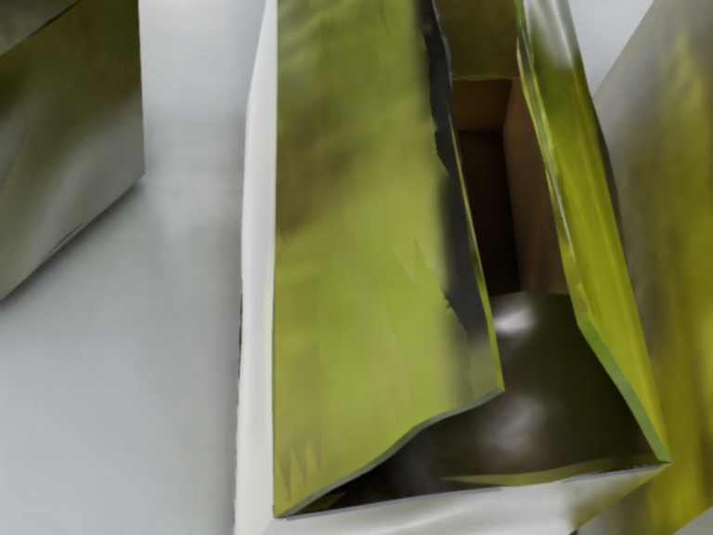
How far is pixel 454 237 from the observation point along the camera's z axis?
171mm

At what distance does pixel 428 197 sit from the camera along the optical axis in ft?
0.587

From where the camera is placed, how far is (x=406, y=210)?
0.596 feet

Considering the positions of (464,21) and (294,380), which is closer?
(294,380)

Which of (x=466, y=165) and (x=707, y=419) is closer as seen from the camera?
(x=707, y=419)

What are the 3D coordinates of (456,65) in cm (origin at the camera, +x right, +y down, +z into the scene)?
(2.8, -5.7, 26.1)

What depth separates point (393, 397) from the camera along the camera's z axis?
165 mm

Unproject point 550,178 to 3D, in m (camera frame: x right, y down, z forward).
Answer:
(0.037, -0.017, 0.177)

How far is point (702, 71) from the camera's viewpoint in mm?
233

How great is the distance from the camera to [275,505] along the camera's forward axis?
6.74 inches

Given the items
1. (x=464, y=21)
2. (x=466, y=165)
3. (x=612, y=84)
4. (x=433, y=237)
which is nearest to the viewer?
(x=433, y=237)

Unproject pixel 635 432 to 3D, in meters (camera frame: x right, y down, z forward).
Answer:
(0.058, 0.034, 0.192)

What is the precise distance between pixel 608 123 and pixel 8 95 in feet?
0.588

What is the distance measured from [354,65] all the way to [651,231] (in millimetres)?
93

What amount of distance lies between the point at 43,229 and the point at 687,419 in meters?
0.180

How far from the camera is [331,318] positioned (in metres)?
0.181

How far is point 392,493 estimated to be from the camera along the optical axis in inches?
6.90

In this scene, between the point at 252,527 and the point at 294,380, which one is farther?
the point at 252,527

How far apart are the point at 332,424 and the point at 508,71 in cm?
13.4

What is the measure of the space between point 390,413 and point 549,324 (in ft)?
0.183

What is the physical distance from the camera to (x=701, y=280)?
0.685 feet

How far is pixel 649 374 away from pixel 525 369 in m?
0.026

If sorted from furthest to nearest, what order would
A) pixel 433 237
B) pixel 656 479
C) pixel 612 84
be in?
pixel 612 84 > pixel 656 479 > pixel 433 237
